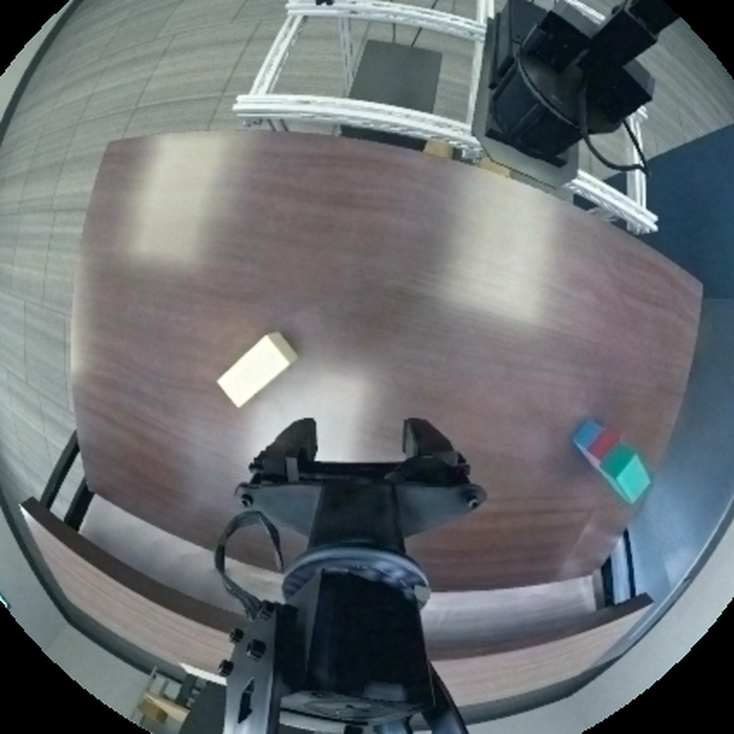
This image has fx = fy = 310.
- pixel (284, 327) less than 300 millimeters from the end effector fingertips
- Yes
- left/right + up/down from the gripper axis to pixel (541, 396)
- You'd move 170 millimeters to the right and 10 millimeters down.
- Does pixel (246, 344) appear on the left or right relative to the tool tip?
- Left!
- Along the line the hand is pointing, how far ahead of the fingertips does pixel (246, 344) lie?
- That'd be 88 millimeters.
